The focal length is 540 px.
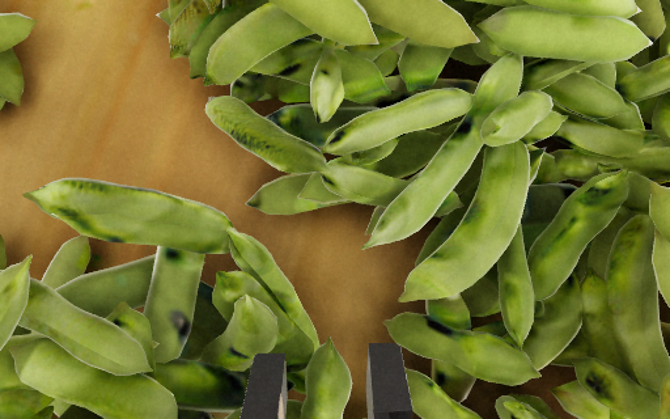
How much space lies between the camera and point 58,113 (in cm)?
19.5

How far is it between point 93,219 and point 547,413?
0.135 meters

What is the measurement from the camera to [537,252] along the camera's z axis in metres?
0.155

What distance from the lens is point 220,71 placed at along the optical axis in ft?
0.515

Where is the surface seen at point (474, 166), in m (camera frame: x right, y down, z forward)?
(0.041, -0.013, 0.159)

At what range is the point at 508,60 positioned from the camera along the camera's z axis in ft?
0.471

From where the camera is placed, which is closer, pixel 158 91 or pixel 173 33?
pixel 173 33

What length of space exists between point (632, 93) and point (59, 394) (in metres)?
0.172

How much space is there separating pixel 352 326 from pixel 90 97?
12.3 cm

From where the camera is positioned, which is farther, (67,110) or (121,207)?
(67,110)

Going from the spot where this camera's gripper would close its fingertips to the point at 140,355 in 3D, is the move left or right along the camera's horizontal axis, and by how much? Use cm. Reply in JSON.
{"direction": "left", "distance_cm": 4.1}

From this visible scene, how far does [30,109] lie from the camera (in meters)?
0.196

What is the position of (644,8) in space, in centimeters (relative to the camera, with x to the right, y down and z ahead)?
(9.2, -6.0, 16.1)

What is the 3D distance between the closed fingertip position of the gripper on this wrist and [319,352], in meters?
0.010

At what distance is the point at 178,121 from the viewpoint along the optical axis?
0.190 metres

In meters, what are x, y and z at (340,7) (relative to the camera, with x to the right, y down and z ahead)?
(0.001, -0.047, 0.127)

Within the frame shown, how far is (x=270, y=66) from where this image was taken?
163 mm

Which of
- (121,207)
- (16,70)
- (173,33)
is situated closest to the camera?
(121,207)

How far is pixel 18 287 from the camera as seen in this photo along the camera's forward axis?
0.103m

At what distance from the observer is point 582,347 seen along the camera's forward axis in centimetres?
15.4

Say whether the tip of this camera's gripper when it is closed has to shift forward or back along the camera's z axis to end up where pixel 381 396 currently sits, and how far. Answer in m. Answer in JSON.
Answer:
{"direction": "back", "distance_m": 0.018}

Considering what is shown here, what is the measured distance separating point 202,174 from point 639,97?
0.459ft

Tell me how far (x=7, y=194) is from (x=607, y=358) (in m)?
0.201

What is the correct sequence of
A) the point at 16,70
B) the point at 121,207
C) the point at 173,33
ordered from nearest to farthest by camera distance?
the point at 121,207 → the point at 173,33 → the point at 16,70

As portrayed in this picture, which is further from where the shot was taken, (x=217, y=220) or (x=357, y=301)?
(x=357, y=301)

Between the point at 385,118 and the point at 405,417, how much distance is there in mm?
73

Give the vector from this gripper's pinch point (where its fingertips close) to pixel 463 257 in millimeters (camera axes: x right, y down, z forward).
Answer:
(36, -26, 11)
